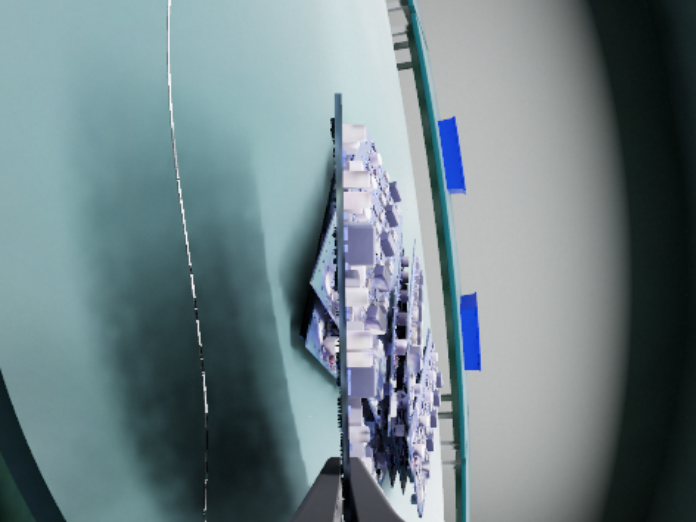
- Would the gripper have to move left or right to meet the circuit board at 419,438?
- right
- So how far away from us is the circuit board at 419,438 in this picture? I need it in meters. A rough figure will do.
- 0.32 metres
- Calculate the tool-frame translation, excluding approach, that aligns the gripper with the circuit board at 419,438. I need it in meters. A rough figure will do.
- right by 0.07 metres, then down by 0.15 metres
